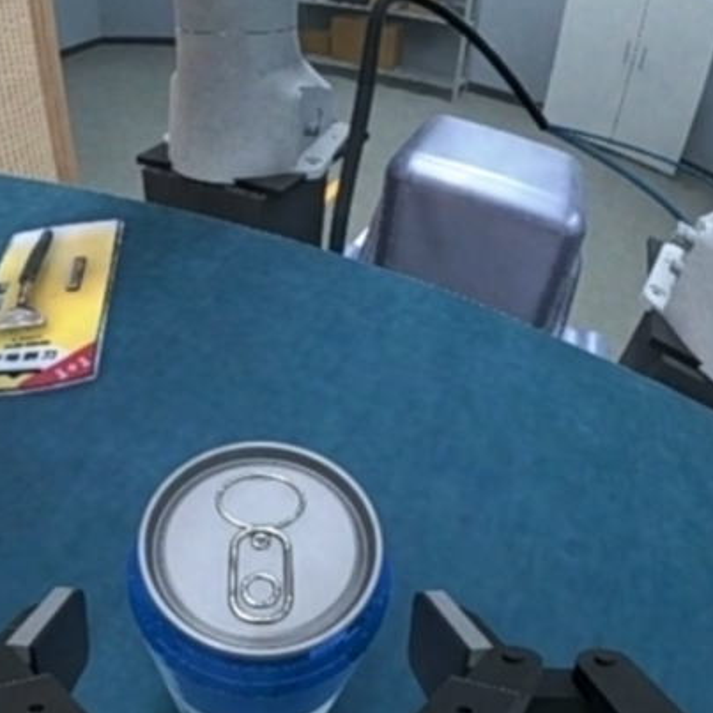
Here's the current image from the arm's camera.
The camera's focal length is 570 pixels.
The yellow razor package at <46, 326> has a depth from the camera of 12.9 inches.
From the viewpoint of this photo, the surface at <252, 98> is 18.2 inches away.
The surface at <450, 264> appears at a camera distance of 22.7 inches.
The distance between the lens and the surface at <206, 517> is 4.8 inches.
The estimated distance from the yellow razor package at <46, 326> to the surface at <92, 581> is 7.3 inches.
From the viewpoint of this photo, the surface at <84, 432> is 10.7 inches away.
